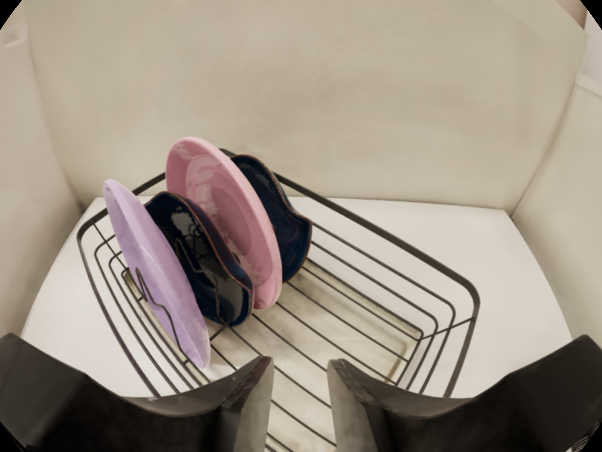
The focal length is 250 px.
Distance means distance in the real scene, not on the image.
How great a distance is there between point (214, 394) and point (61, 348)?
43.2 centimetres

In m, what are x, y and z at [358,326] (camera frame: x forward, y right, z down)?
(0.312, 0.079, 0.137)

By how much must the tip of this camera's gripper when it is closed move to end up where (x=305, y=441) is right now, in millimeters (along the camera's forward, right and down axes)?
(93, 5, 178)

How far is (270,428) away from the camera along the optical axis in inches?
8.41

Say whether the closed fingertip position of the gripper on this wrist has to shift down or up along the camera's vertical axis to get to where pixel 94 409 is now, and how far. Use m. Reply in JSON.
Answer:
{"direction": "up", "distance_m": 0.045}

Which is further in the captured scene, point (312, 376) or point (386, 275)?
point (386, 275)

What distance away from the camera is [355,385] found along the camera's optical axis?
0.070 meters

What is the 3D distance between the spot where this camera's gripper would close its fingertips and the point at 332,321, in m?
0.221

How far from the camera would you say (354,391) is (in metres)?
0.065

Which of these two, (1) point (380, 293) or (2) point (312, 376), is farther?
(1) point (380, 293)

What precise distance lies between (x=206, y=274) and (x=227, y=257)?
8.5 centimetres

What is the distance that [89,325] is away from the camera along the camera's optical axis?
10.74 inches

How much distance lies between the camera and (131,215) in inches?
5.22

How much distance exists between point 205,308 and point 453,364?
35.7 centimetres

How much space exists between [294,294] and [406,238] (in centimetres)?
24.4

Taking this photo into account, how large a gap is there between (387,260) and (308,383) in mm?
241

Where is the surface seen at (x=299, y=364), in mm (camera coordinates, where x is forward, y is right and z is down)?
(275, -2, 172)

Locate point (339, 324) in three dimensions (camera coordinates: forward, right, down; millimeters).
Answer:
(315, 52, 133)

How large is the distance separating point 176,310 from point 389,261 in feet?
1.159

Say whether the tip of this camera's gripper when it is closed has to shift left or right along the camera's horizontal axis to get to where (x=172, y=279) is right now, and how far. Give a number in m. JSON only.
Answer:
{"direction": "left", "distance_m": 0.080}

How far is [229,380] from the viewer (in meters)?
0.070

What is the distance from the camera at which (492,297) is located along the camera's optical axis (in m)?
0.347

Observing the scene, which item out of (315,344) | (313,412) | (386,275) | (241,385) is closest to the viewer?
(241,385)

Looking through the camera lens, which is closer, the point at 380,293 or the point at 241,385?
the point at 241,385

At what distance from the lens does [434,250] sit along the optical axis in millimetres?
424

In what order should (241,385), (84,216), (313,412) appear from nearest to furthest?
(241,385) < (313,412) < (84,216)

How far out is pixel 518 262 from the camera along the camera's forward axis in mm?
404
